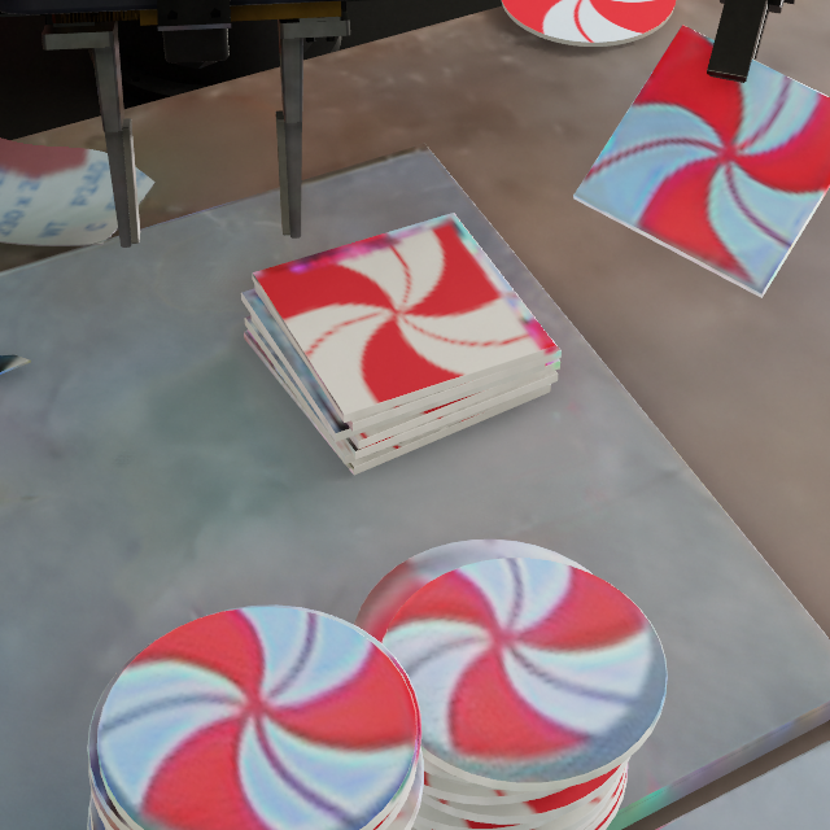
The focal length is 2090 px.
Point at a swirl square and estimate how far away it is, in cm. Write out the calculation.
Position in the image: (702, 152)
Edges: (627, 109), (816, 208)
Apparent size = √((816 - 627)² + (208 - 109)²) = 213 px
Real size ≈ 10.0 cm
Distance from the camera = focal length × real size / apparent size = 2090 × 10.0 / 213 = 98.1 cm
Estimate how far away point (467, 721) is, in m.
0.701
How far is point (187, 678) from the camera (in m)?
0.660
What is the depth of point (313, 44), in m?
1.571
